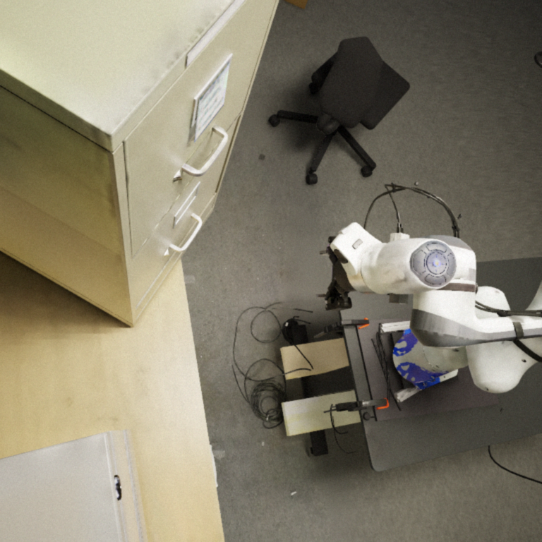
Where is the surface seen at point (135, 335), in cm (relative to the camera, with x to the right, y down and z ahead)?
(-32.6, 15.5, 106.5)

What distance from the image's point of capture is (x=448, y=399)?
139.9 centimetres

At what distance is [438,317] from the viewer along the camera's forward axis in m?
0.70

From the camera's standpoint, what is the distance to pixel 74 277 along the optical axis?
2.966ft

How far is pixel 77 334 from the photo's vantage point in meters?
1.03

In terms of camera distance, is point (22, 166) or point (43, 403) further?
point (43, 403)

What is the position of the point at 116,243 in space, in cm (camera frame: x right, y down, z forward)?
(-20.5, -3.6, 59.1)

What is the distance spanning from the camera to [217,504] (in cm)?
99.4

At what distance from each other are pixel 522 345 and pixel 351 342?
0.52m

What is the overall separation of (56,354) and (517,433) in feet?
4.58

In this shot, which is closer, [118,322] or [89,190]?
[89,190]

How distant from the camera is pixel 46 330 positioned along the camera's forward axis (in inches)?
40.04

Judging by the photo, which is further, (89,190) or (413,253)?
(413,253)

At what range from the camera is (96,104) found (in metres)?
0.37

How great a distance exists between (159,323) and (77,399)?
244mm

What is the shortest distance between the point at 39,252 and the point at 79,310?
0.751ft

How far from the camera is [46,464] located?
356 mm

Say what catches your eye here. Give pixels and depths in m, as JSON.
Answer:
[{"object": "note card", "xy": [214, 104], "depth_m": 0.578}, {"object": "chair", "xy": [346, 92], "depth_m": 1.935}]
